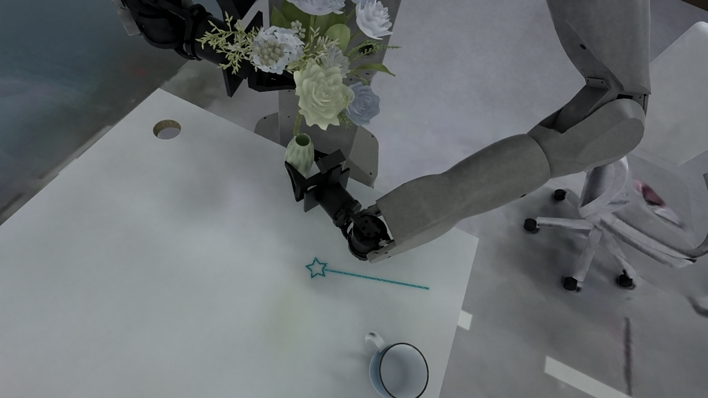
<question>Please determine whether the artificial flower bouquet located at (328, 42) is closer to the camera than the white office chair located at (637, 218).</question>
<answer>Yes</answer>
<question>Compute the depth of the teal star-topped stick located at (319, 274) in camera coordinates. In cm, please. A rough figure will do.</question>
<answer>64 cm</answer>
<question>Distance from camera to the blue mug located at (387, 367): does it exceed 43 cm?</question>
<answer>Yes</answer>
